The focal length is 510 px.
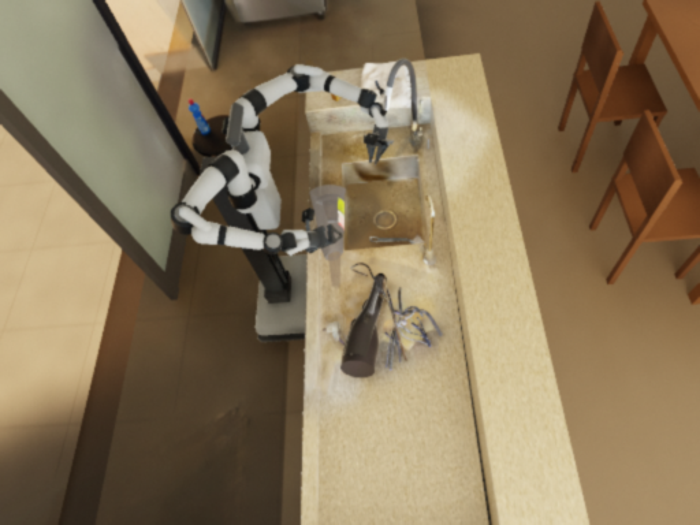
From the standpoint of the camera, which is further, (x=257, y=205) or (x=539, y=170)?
(x=539, y=170)

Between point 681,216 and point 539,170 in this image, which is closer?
point 681,216

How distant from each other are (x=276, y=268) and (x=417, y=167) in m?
0.861

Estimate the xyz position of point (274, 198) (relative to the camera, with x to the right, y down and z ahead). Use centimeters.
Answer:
(-31.3, -26.2, 209.4)

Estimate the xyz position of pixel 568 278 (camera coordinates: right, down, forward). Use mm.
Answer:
(1225, 88, 2852)

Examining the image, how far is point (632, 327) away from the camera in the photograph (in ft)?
8.744

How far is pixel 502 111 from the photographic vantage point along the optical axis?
355.2cm

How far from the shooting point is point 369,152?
1.951 metres

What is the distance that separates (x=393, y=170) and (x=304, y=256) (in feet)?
3.034

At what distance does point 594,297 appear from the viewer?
2776 millimetres

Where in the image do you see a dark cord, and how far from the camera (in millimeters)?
(404,312), 1707 millimeters

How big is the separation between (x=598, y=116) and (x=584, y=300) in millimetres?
1014

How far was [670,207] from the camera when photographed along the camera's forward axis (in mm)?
2474

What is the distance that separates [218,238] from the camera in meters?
1.594

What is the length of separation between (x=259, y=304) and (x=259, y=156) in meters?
1.151

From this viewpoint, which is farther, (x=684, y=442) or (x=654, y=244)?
(x=654, y=244)

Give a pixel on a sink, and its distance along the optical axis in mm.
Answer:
[412, 170], 2187 mm

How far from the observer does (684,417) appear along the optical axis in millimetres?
2415

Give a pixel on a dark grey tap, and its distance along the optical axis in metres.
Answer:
(409, 66), 1.745 metres

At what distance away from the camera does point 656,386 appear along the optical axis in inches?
98.51
